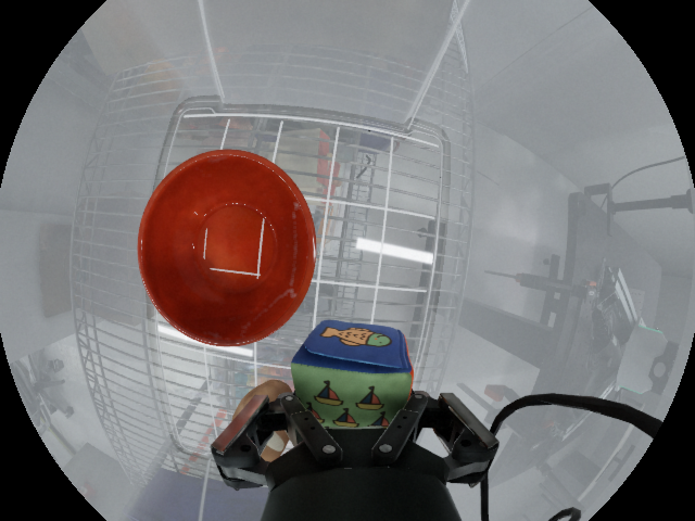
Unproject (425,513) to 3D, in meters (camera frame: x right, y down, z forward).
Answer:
(0.022, 0.071, 0.039)

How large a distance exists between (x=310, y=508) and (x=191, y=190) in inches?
9.24

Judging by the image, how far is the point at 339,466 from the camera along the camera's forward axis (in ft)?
0.264

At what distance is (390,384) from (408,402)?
0.68 inches

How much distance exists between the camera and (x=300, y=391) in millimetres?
141

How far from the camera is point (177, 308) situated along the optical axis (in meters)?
0.177

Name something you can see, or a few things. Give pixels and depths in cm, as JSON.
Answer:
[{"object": "red bowl", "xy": [240, 306], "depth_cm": 21.1}]

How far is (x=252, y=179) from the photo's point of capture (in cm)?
19.4

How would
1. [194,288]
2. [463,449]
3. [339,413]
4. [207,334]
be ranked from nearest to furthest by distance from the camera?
1. [463,449]
2. [339,413]
3. [207,334]
4. [194,288]

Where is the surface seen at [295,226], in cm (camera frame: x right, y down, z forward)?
(-4.3, -2.9, 20.0)

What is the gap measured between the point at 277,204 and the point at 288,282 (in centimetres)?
6.9

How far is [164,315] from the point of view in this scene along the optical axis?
0.535 feet

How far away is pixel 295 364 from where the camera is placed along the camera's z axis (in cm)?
14.1

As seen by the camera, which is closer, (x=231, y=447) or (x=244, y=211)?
(x=231, y=447)

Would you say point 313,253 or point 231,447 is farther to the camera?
point 313,253

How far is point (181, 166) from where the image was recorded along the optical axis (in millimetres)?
158

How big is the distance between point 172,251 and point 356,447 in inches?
8.69

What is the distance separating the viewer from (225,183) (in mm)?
197
